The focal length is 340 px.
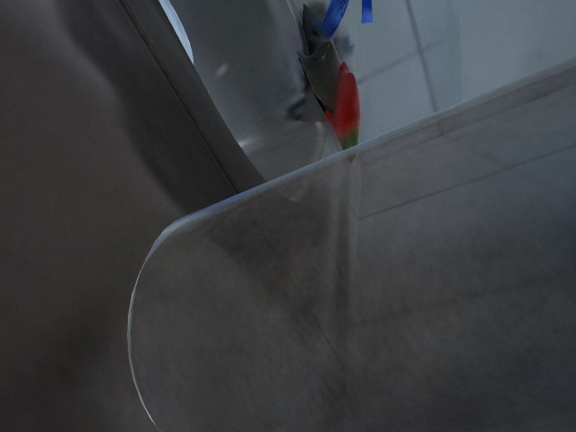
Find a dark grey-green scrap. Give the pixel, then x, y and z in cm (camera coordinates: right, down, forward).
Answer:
(318, 67), at (4.0, -19.9, 45.3)

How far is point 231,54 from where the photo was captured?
510mm

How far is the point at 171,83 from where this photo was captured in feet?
0.438

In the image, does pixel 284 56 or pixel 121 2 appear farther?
pixel 284 56

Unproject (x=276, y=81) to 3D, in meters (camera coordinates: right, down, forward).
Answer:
(-0.017, -0.207, 0.520)

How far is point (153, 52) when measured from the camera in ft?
0.422

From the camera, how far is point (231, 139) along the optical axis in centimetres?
16.4

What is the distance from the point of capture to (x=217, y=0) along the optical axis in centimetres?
48.2

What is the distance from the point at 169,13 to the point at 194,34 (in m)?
0.083

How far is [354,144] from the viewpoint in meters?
0.522

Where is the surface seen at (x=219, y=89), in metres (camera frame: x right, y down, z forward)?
(-0.108, -0.199, 0.533)

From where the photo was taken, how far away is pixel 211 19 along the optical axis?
493 millimetres

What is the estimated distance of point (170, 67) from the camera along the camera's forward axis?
0.440 ft

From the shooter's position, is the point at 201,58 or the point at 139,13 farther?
the point at 201,58

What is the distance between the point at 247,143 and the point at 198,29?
0.180 metres

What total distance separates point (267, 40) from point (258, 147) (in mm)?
161

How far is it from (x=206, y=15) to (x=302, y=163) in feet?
1.034

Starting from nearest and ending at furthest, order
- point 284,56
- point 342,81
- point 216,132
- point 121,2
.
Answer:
point 121,2 < point 216,132 < point 342,81 < point 284,56
